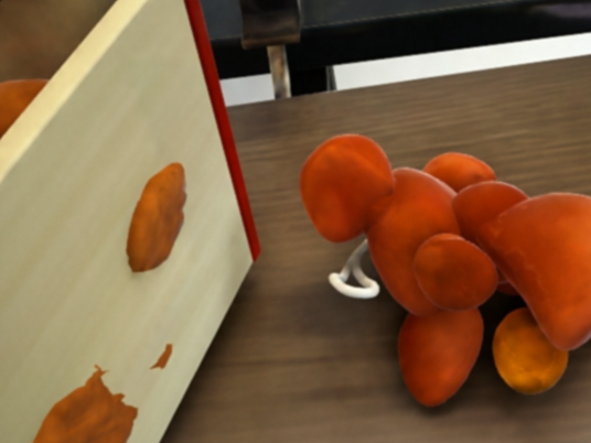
Operator: Estimate the real-world distance between pixel (432, 171) and the orange plush toy at (457, 256).
Robot: 54 mm.
Operator: Give the depth of the orange plush toy at (457, 256) relative to the camera.
Robot: 170 mm.
Operator: Of pixel (432, 171) and pixel (47, 24), which lies nearer to the camera?
Robot: Pixel (47, 24).
Operator: What's the distance from my viewpoint to pixel (88, 186)?
Robot: 140 mm.
Operator: Between pixel (84, 211) and pixel (47, 24), what's the distance?
Robot: 48 mm.
Operator: Please tell me whether pixel (192, 139) or pixel (311, 406) is farther from the camera.
Robot: Pixel (311, 406).
